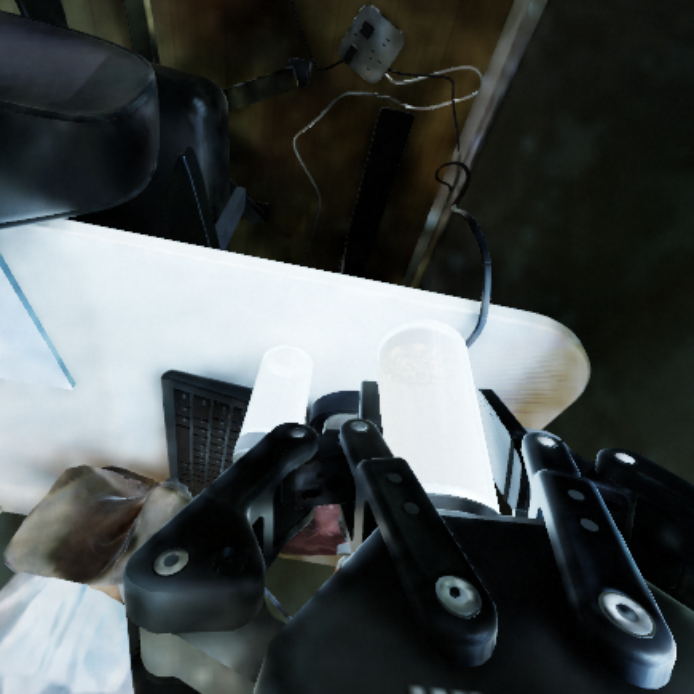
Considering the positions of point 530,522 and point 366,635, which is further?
point 530,522

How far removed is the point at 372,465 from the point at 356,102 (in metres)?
0.908

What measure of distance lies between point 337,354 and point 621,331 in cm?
26.6

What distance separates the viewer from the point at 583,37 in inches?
18.12

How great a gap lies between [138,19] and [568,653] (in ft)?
3.150

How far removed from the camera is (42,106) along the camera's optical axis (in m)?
0.257

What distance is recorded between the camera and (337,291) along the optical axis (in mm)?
261

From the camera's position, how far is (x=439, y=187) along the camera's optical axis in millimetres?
929

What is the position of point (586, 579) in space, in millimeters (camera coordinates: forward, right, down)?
(72, 39, 36)

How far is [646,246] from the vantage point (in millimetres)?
343

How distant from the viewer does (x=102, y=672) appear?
2.133 ft

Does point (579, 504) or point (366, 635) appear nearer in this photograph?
point (366, 635)

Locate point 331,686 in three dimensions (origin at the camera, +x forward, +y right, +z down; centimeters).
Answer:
(6.0, -0.3, 4.5)

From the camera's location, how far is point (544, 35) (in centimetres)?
55.7

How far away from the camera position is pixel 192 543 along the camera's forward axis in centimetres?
7.7

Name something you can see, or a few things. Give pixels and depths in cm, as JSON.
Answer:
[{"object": "clear container", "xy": [292, 369], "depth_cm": 29.3}, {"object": "power strip", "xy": [369, 59], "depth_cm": 68.4}]

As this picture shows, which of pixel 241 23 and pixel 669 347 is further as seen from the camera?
pixel 241 23

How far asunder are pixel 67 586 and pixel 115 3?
1101 mm
